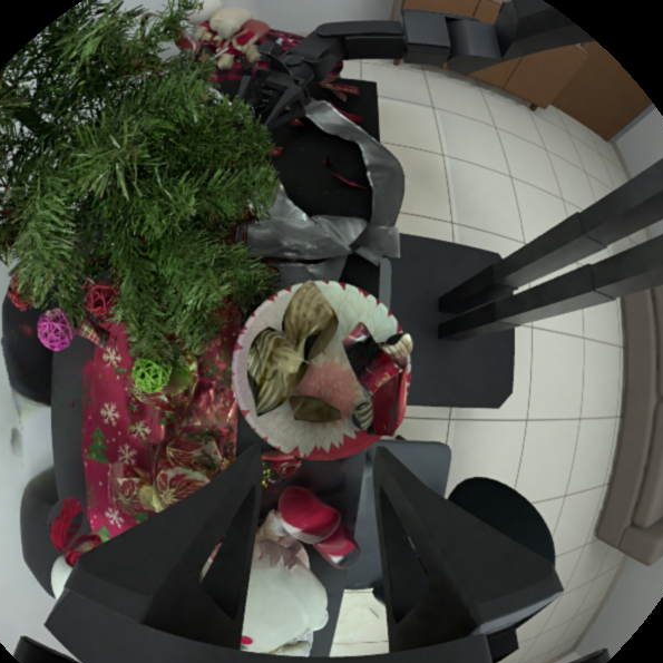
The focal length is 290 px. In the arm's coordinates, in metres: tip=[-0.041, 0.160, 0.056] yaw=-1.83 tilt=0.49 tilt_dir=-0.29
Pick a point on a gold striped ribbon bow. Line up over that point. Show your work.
Gold striped ribbon bow: pixel (271, 350)
Spot straight below the gripper: (317, 412)
Gap right in the picture: about -0.036 m
Gap up in the picture: about 0.049 m
Picture right, in the arm's axes = (cos(yaw), sin(yaw)) = (cos(-1.83), sin(-1.83)) = (-0.256, -0.967)
Picture up, in the arm's axes = (-sin(yaw), cos(yaw)) = (0.967, -0.256)
Move = gap right * picture right + gap up * picture up = -0.036 * (-0.256, -0.967) + 0.049 * (0.967, -0.256) = (0.057, 0.022) m
Goal = tip + move = (-0.041, 0.160) + (0.057, 0.022) = (0.016, 0.182) m
Length of the move = sqrt(0.057^2 + 0.022^2) = 0.061 m
Already lined up (within 0.02 m)? 0.061 >= 0.02, so no
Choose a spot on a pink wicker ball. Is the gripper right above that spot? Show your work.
Pink wicker ball: pixel (64, 329)
Spot straight below the gripper: (317, 412)
Gap right in the picture: about -0.259 m
Gap up in the picture: about 0.071 m
Picture right, in the arm's axes = (cos(yaw), sin(yaw)) = (cos(-1.83), sin(-1.83)) = (-0.256, -0.967)
Picture up, in the arm's axes = (-sin(yaw), cos(yaw)) = (0.967, -0.256)
Move = gap right * picture right + gap up * picture up = -0.259 * (-0.256, -0.967) + 0.071 * (0.967, -0.256) = (0.135, 0.232) m
Goal = tip + move = (-0.041, 0.160) + (0.135, 0.232) = (0.094, 0.392) m
Length of the move = sqrt(0.135^2 + 0.232^2) = 0.268 m
Lined up (within 0.02 m)? 0.268 >= 0.02, so no
